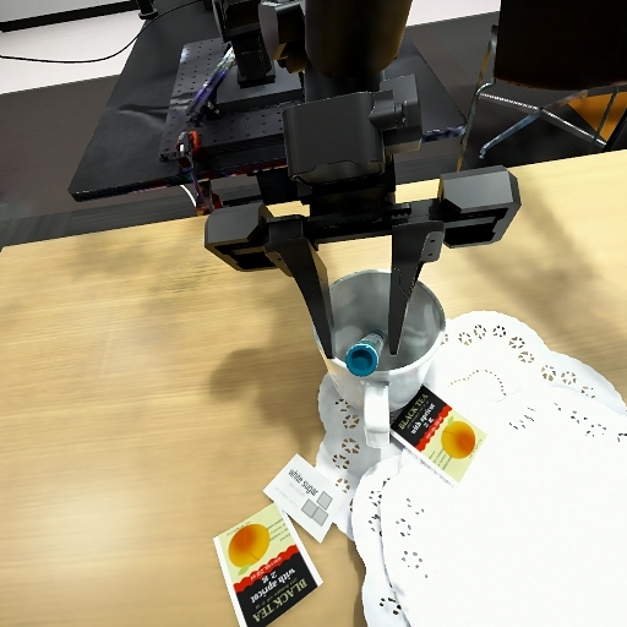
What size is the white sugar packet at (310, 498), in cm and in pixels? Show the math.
Real size ≈ 5.3 cm
Opposite edges: (280, 471), (334, 519)
Apparent size = sqrt((334 - 280)^2 + (519 - 471)^2) = 72 px
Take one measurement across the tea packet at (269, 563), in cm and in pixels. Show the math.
Real size ≈ 5.7 cm
Opposite edges: (227, 586), (303, 546)
Apparent size = sqrt((303 - 227)^2 + (586 - 546)^2) = 86 px
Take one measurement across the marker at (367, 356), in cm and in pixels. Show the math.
Real size ≈ 1.8 cm
Opposite edges: (355, 344), (377, 365)
Apparent size = sqrt((377 - 355)^2 + (365 - 344)^2) = 30 px
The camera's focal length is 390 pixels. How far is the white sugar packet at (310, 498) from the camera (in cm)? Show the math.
Distance from the camera = focal length * real size / apparent size = 390 * 5.3 / 72 = 28.7 cm
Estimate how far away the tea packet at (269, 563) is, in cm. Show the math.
Distance from the camera = focal length * real size / apparent size = 390 * 5.7 / 86 = 25.8 cm
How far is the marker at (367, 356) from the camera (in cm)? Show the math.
Distance from the camera = focal length * real size / apparent size = 390 * 1.8 / 30 = 23.4 cm
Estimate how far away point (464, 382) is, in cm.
33.7
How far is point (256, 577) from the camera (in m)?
0.27
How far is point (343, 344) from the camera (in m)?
0.36
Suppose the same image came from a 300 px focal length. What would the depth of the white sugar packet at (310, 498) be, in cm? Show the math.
Distance from the camera = focal length * real size / apparent size = 300 * 5.3 / 72 = 22.1 cm
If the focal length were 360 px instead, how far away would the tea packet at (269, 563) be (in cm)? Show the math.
Distance from the camera = focal length * real size / apparent size = 360 * 5.7 / 86 = 23.9 cm
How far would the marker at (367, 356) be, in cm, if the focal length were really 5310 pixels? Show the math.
Distance from the camera = focal length * real size / apparent size = 5310 * 1.8 / 30 = 318.6 cm
